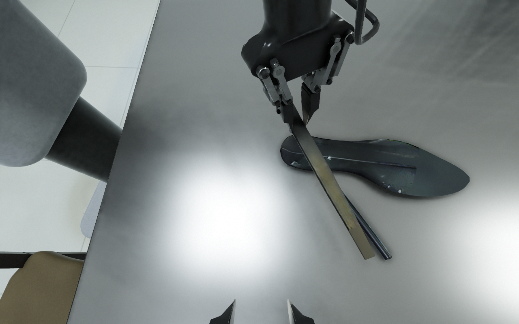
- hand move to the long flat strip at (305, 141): Right: 5 cm; up: 13 cm; forward: 11 cm
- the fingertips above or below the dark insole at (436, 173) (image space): Below
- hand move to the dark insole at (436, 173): Right: 26 cm; up: 8 cm; forward: 18 cm
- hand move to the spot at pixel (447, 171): Right: 27 cm; up: 9 cm; forward: 18 cm
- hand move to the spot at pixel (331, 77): Right: 7 cm; up: 18 cm; forward: 6 cm
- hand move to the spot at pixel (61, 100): Left: 30 cm; up: 19 cm; forward: 19 cm
